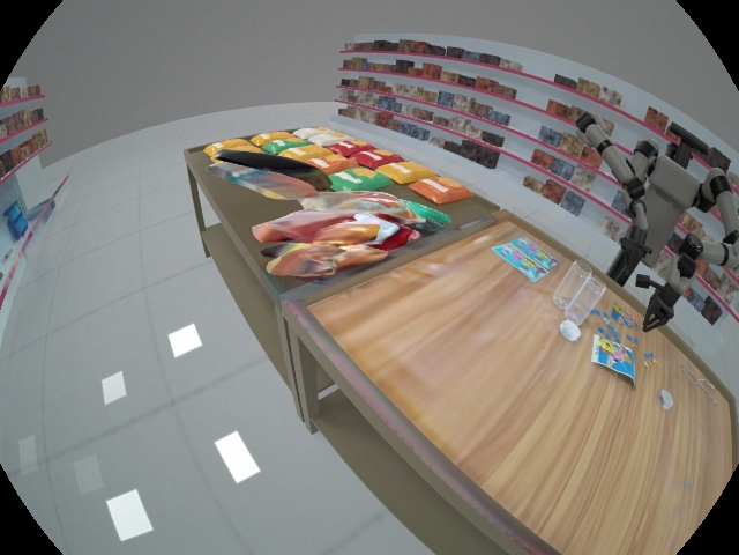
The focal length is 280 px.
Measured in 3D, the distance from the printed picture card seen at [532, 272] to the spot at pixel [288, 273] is 62.7 centimeters.
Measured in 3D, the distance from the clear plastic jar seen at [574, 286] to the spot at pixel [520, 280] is 14.8 centimeters.
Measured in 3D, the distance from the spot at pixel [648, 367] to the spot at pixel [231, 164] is 124.3 centimeters.
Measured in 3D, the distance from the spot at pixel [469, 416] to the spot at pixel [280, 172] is 70.2 centimeters.
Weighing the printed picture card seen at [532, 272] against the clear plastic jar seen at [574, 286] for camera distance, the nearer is the clear plastic jar.
